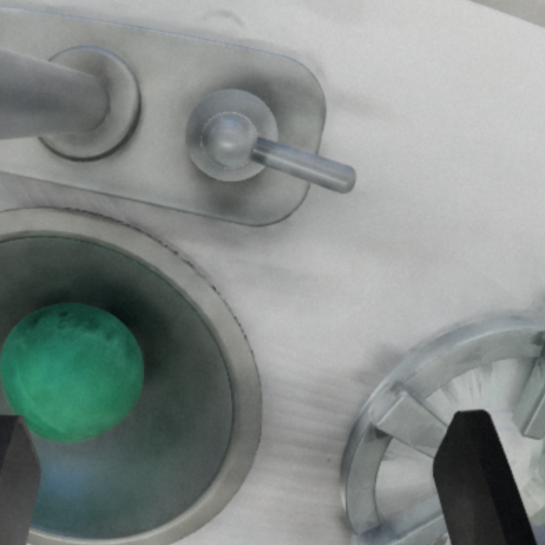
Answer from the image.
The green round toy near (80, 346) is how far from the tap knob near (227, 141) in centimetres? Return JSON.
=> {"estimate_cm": 12.8}
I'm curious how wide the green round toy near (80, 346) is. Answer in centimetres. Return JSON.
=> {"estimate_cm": 6.2}
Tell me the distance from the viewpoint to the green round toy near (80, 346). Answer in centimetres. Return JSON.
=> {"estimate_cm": 22.7}
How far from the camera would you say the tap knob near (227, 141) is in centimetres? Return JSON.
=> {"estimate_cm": 13.3}
